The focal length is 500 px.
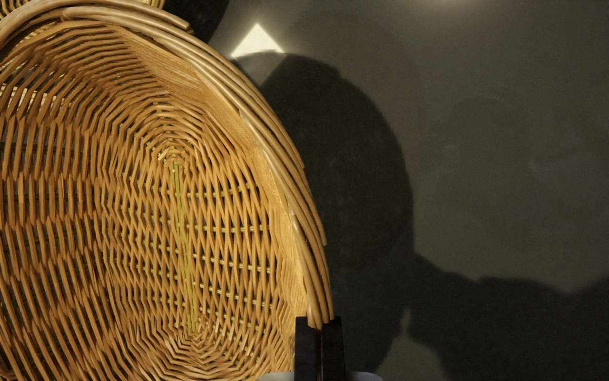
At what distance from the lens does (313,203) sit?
0.153 meters

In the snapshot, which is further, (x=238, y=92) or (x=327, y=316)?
(x=327, y=316)

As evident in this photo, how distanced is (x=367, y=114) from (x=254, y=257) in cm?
10.5

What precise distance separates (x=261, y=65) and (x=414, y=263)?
14.5 centimetres

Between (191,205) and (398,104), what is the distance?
0.122 meters

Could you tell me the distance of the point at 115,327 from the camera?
26.3 cm

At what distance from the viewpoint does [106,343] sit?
10.25 inches

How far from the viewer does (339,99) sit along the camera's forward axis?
0.278 meters

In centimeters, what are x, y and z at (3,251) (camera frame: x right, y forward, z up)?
(-13.1, 21.8, -2.7)

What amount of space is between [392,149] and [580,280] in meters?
0.120

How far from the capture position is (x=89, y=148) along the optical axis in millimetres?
226

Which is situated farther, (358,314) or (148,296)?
(358,314)

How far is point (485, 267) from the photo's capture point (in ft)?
0.915

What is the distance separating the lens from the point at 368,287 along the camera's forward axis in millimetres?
308

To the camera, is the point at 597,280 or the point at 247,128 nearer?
the point at 247,128

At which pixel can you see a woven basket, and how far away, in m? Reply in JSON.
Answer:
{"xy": [176, 75], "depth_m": 0.173}

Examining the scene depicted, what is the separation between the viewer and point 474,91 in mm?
253

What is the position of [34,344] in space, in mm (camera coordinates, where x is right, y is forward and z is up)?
(-130, 241, -74)
